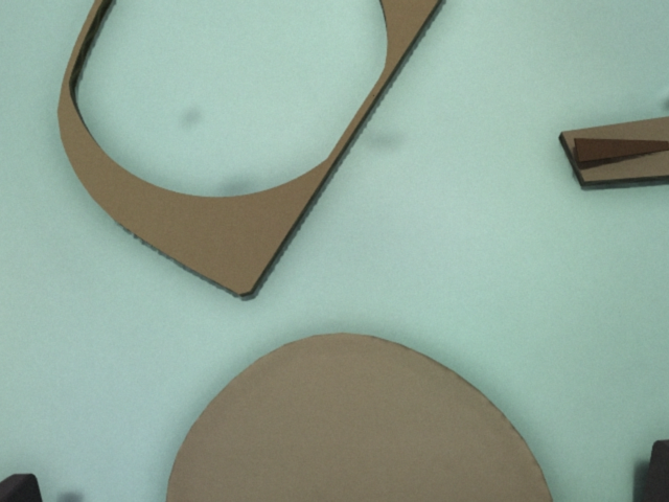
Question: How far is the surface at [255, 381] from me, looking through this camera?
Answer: 12.3 centimetres

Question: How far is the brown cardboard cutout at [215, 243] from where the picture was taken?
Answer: 13.0 centimetres

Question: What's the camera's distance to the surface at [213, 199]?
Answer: 13.2 centimetres

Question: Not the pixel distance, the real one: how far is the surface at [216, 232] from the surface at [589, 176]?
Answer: 5.8 centimetres

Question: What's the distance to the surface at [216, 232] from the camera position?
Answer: 13.0 centimetres

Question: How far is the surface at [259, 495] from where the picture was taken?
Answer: 11.9 centimetres

